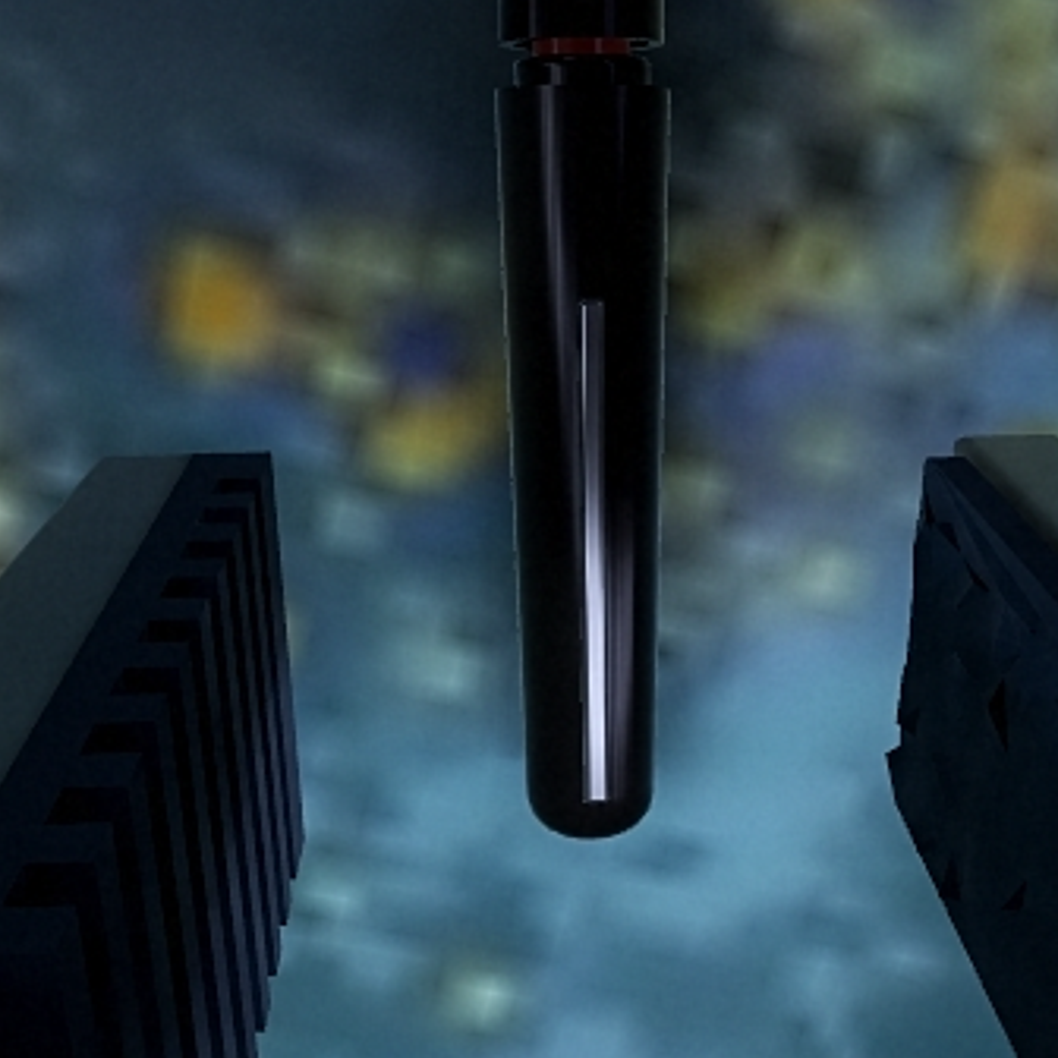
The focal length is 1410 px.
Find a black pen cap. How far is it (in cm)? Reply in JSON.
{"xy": [568, 231], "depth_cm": 9.6}
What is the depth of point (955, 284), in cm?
11.2
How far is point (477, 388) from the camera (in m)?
0.111
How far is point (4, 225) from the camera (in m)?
0.105
